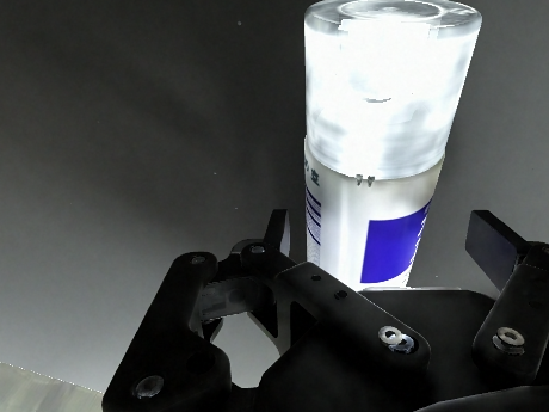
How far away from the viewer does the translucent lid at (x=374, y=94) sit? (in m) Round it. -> 0.11m
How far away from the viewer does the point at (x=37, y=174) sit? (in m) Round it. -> 0.22m
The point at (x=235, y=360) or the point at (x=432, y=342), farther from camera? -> the point at (x=235, y=360)
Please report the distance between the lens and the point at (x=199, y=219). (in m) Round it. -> 0.23m
